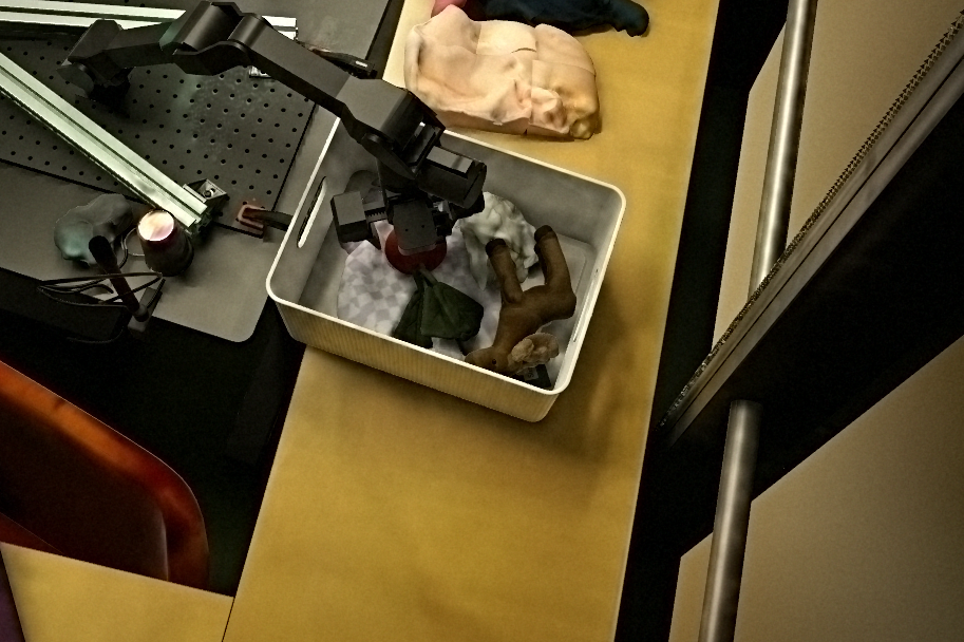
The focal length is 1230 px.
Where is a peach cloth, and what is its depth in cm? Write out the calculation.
Position in the image: (440, 57)
Opposite edges: (404, 60), (595, 82)
Size in pixels = sqrt((595 - 404)^2 + (82 - 60)^2) = 192 px
Actual size ≈ 27.1 cm
Depth = focal length * actual size / size in pixels = 1230 * 27.1 / 192 = 173.6 cm
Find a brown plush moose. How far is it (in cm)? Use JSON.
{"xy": [524, 352], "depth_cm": 153.1}
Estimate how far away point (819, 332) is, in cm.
119.2
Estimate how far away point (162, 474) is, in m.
1.532
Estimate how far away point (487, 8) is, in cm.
179.3
